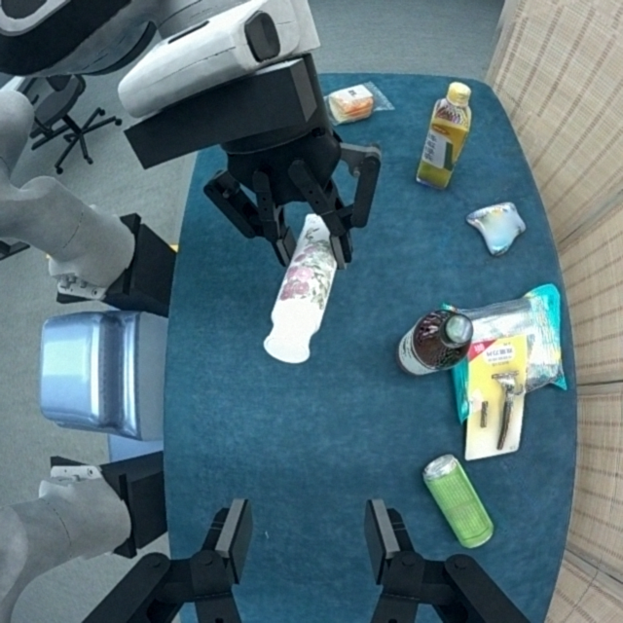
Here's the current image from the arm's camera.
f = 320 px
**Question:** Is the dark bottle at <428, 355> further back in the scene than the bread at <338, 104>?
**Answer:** no

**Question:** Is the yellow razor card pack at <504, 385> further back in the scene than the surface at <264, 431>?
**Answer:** no

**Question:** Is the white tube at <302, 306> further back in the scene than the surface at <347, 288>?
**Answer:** no

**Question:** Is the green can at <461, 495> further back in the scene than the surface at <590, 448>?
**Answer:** no

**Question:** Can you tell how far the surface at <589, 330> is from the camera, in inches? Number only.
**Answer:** 26.0

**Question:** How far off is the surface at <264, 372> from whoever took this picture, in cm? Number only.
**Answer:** 47.5

